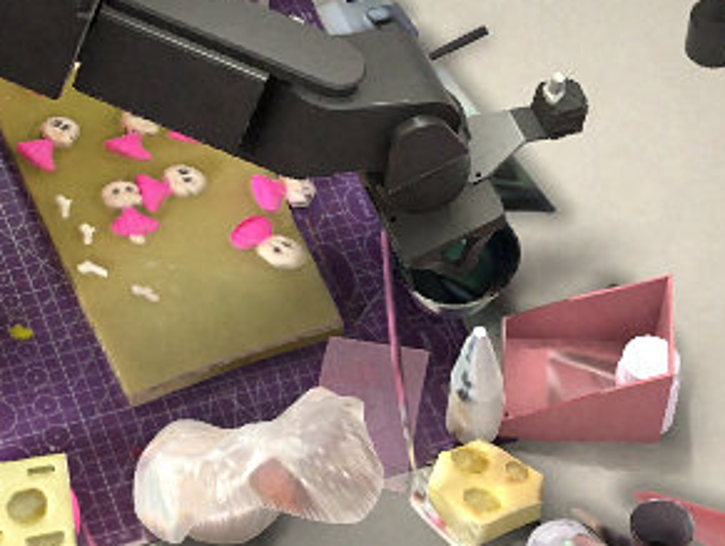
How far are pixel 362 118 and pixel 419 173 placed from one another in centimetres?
6.6

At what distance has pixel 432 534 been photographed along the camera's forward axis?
2.183 m

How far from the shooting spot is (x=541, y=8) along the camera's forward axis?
8.003 feet

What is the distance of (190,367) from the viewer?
223.2 centimetres

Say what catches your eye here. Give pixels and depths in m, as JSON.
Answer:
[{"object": "pink organizer box", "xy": [551, 390], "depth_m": 2.249}, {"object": "pink dress doll", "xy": [267, 250], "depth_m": 2.283}, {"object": "olive board", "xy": [160, 352], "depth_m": 2.239}]

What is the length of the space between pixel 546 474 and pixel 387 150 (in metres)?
0.239

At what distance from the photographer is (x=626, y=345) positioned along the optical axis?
7.443ft

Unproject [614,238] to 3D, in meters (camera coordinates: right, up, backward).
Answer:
(0.158, 0.022, -2.325)

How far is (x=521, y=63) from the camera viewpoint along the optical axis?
2.409 metres

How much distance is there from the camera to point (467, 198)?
2.184m

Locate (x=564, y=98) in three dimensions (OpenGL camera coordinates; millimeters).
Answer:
(120, 103, -2192)

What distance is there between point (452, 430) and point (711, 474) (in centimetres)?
15.8

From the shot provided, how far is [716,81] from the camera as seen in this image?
2.408m

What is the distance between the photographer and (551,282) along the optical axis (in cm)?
230.1

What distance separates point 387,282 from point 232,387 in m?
0.122
